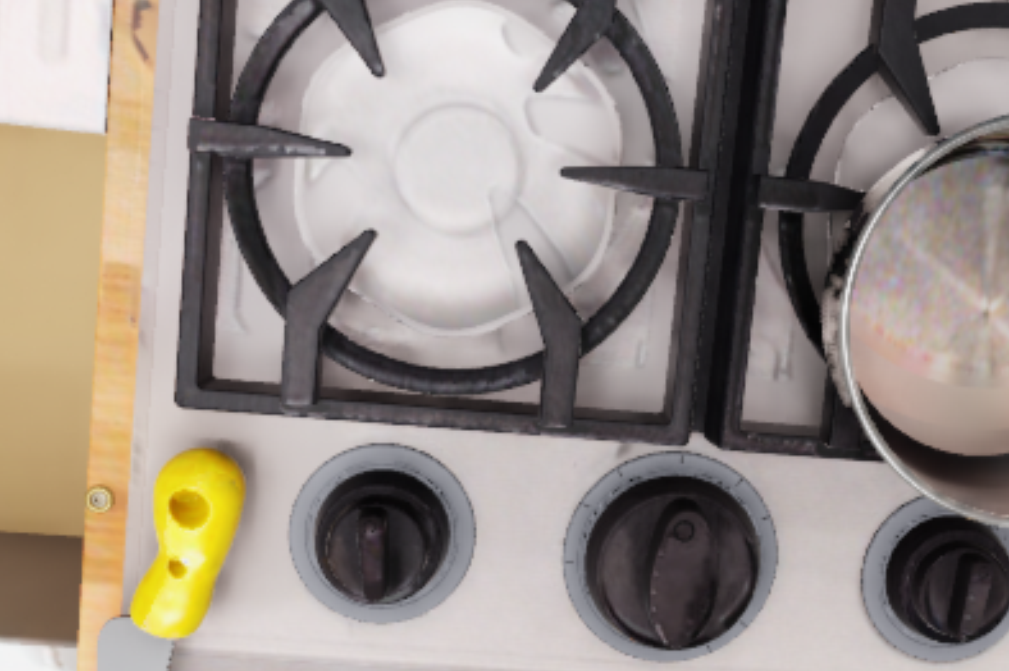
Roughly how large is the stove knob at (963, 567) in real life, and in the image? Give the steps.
True size ≈ 3.7 cm
Edges: (904, 627), (995, 535)
Size in the image = √((995 − 904)² + (627 − 535)²) = 129 px
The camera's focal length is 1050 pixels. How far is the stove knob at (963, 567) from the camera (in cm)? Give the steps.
Distance from the camera = focal length × true size ÷ size in the image = 1050 × 3.7 ÷ 129 = 30.1 cm
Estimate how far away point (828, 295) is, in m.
0.26
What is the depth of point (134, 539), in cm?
29.0
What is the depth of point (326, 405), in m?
0.28
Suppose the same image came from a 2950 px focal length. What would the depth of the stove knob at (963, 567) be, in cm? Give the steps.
Distance from the camera = focal length × true size ÷ size in the image = 2950 × 3.7 ÷ 129 = 84.6 cm
